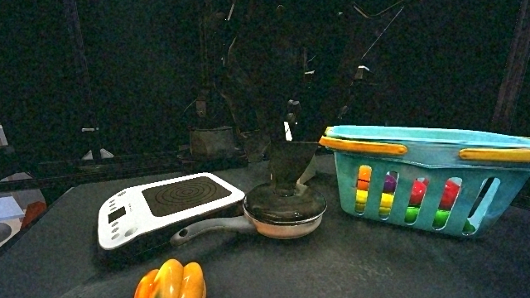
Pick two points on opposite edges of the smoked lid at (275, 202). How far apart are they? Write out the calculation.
Actual size ≈ 11.5 cm
Opposite edges: (242, 202), (326, 204)
Size in the image = √((326 - 242)² + (204 - 202)²) = 84 px
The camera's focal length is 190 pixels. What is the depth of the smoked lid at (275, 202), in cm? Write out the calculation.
Depth = focal length · actual size / size in the image = 190 · 11.5 / 84 = 26.0 cm
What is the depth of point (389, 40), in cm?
52.7
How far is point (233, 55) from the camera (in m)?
0.070
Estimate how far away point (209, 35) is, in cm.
53.0
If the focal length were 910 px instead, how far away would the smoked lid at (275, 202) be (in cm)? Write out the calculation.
Depth = focal length · actual size / size in the image = 910 · 11.5 / 84 = 124.6 cm
